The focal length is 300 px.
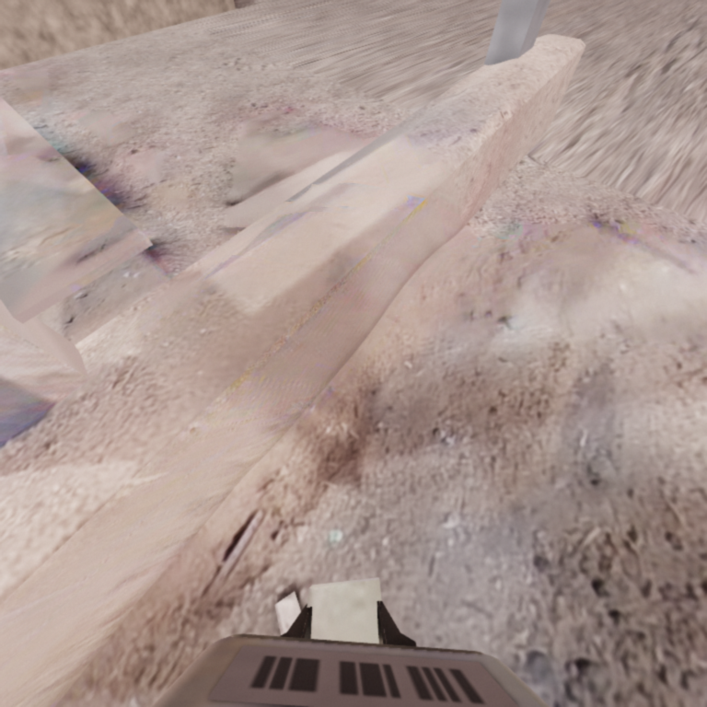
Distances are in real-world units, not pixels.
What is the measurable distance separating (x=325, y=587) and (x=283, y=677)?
139 mm

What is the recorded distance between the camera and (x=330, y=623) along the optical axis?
13.7 centimetres

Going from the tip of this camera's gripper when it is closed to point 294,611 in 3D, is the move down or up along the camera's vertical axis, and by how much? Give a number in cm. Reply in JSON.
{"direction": "down", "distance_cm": 5.4}

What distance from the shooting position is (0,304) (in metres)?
0.145

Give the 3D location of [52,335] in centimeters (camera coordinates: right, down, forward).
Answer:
(-17.6, -1.0, 17.5)

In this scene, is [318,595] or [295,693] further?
[318,595]

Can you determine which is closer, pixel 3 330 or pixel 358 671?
pixel 358 671

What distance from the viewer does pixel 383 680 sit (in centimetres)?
3.0

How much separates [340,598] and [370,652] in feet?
0.437

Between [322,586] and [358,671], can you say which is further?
[322,586]

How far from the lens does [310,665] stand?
0.106 ft

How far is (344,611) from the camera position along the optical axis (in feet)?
0.460

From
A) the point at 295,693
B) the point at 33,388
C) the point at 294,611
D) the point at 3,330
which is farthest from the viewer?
the point at 294,611

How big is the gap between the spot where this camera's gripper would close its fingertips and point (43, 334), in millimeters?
213

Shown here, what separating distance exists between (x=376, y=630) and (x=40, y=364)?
0.205 meters

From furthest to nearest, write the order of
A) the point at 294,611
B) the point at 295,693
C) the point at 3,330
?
the point at 294,611
the point at 3,330
the point at 295,693

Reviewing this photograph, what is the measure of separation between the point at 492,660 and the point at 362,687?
19mm

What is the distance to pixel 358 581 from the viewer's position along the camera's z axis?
5.88 inches

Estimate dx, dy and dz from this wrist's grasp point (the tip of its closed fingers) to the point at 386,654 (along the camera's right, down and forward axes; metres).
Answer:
(0.008, -0.087, -0.111)

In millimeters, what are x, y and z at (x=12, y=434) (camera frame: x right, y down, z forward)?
(-173, 41, 151)

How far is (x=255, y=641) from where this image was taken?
0.122 ft

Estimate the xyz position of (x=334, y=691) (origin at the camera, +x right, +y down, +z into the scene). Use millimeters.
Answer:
(-2, 32, 28)

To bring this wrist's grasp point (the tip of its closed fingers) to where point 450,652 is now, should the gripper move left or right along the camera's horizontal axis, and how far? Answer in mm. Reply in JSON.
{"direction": "right", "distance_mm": 16}

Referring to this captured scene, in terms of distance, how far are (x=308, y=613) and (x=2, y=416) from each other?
6.77 inches

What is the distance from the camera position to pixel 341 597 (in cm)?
14.3

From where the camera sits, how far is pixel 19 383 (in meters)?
0.143
